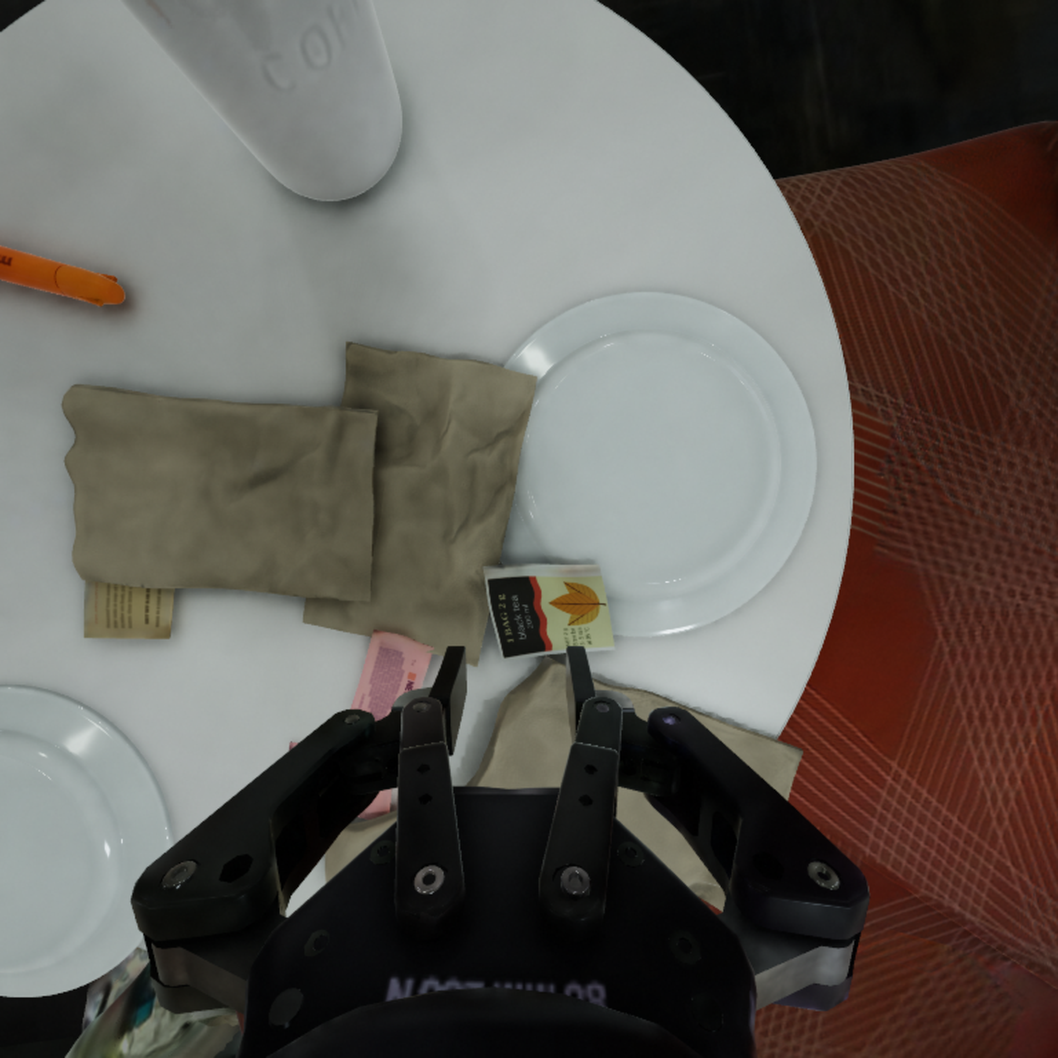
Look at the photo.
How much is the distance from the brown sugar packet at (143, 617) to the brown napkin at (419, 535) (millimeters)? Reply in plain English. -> distance from the brown sugar packet at (143, 617) to the brown napkin at (419, 535) is roughly 164 millimeters
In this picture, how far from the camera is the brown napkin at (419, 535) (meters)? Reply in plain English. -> The range from the camera to the brown napkin at (419, 535) is 0.245 meters.
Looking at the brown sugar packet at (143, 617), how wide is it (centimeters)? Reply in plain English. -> The true width of the brown sugar packet at (143, 617) is 3.0 centimeters.
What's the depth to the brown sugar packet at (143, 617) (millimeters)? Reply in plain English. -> Measured from the camera, the brown sugar packet at (143, 617) is 252 millimeters away.
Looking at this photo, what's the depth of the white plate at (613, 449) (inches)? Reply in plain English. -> In camera coordinates, the white plate at (613, 449) has a depth of 9.2 inches.
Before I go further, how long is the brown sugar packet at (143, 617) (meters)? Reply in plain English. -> The true length of the brown sugar packet at (143, 617), not its pixel size, is 0.049 meters.
